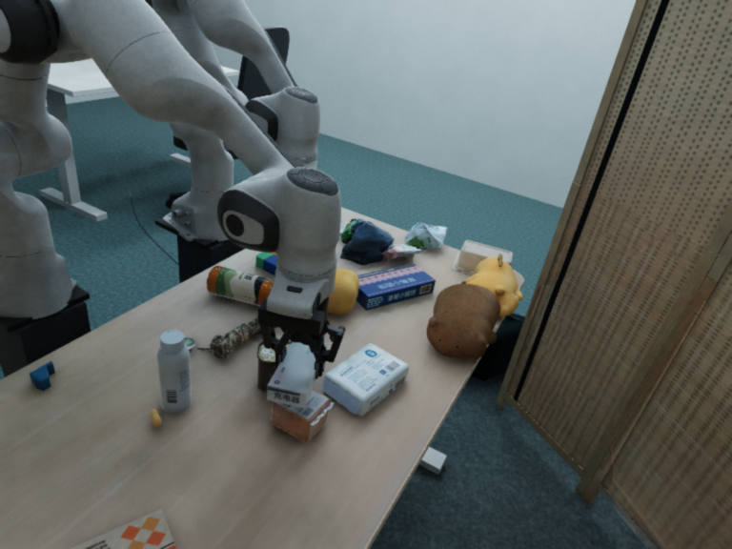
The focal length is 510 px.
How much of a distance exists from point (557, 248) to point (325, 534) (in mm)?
1281

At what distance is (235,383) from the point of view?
0.985 metres

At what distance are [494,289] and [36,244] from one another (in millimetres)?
1019

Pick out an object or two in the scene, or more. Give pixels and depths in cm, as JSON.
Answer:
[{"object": "amber tea bottle", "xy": [247, 289], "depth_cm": 116.9}, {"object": "white tissue pack", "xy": [379, 369], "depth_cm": 100.7}, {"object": "white bottle", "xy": [178, 402], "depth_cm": 89.2}, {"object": "small white box", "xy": [299, 381], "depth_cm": 81.4}, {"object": "brown plush toy", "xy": [461, 315], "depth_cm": 112.4}]

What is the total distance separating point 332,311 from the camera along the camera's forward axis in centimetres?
119.5

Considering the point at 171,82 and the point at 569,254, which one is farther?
the point at 569,254

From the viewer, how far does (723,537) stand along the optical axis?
133.8cm

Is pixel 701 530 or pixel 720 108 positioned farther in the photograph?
pixel 701 530

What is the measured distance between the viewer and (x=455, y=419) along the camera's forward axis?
2001mm

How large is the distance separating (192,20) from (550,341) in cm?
147.7

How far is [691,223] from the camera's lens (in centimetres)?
133.5

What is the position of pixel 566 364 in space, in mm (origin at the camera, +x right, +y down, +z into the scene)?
(689, 309, 1760)

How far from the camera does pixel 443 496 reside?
1.699m

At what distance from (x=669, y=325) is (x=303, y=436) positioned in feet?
3.598

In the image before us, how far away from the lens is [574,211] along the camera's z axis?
1.645 meters

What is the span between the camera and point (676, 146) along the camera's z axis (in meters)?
1.341

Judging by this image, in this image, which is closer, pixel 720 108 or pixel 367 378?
pixel 367 378

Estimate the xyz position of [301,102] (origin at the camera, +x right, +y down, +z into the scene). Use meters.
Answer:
(-0.130, -0.348, 1.038)
